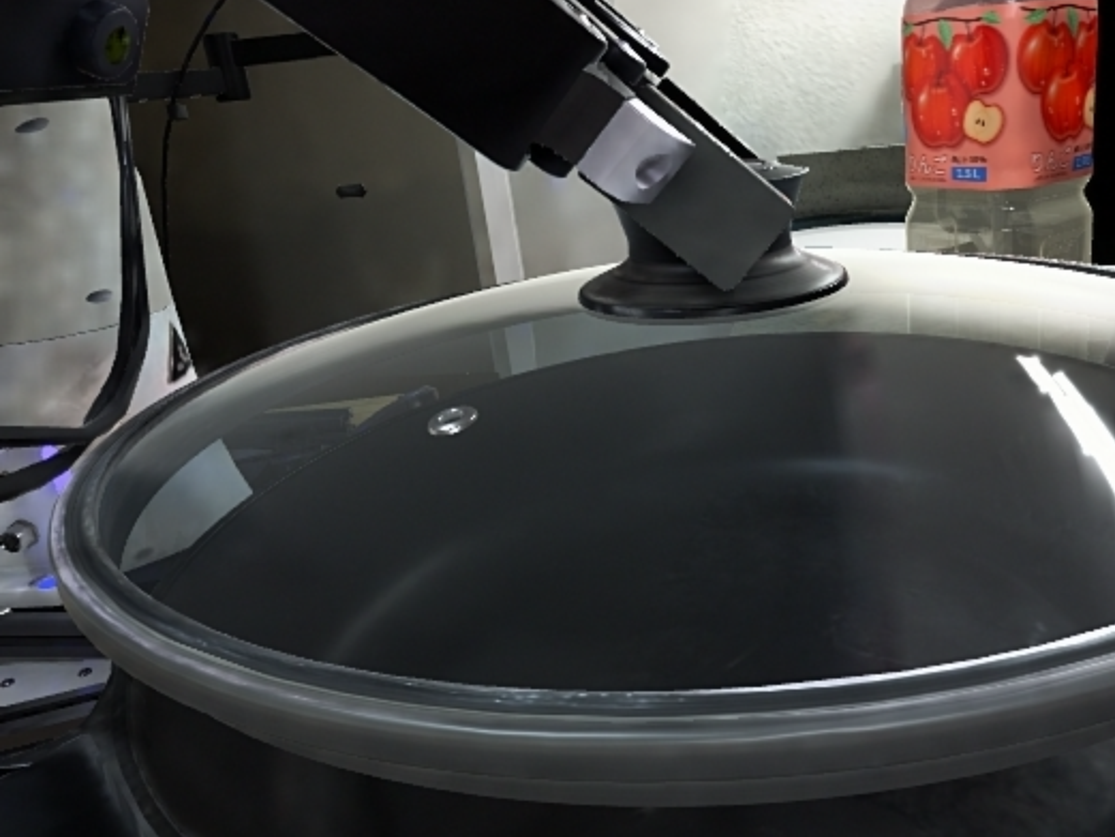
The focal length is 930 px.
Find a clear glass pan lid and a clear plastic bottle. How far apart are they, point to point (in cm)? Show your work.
Clear glass pan lid: pixel (972, 604), depth ~ 10.7 cm
Clear plastic bottle: pixel (1028, 108), depth ~ 44.6 cm
Gap across the image ~ 19.8 cm
Depth gap = 44.6 - 10.7 = 33.9 cm
Straight-line distance = sqrt(gap across the image**2 + depth gap**2) = sqrt(19.8**2 + 33.9**2) = 39.3 cm
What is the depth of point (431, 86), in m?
0.15
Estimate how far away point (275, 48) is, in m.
0.92
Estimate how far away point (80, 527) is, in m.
0.15
